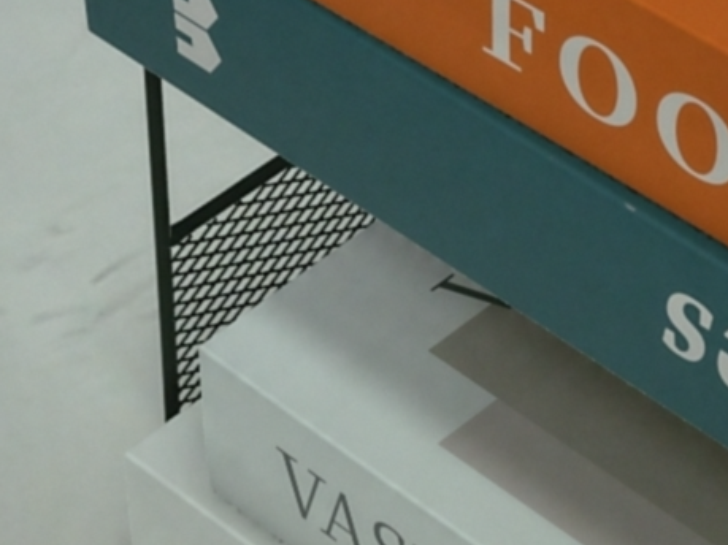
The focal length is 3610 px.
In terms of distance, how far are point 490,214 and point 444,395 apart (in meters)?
0.100

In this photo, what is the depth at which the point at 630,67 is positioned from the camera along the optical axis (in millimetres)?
574

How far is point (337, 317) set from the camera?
0.730 m

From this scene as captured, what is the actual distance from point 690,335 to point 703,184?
30 mm

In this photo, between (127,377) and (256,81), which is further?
(127,377)

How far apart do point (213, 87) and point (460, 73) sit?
0.237ft

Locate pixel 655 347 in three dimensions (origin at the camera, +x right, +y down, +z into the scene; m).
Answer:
(0.049, 0.013, 0.604)

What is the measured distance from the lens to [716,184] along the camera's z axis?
57.4 cm

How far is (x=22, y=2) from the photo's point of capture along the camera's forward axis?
968 millimetres

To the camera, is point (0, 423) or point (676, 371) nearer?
point (676, 371)

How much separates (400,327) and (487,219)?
0.109m

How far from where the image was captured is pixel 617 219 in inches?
23.38

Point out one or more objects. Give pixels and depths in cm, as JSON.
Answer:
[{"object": "dark teal book", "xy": [639, 323], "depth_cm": 60.4}, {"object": "black wire shelf", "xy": [172, 388], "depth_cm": 78.0}]

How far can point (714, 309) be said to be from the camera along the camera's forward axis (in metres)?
0.586

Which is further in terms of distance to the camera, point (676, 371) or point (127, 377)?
point (127, 377)

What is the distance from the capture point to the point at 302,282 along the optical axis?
738 mm

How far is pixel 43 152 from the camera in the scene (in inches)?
36.37

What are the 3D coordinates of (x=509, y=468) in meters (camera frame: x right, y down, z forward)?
(0.028, 0.038, 0.699)
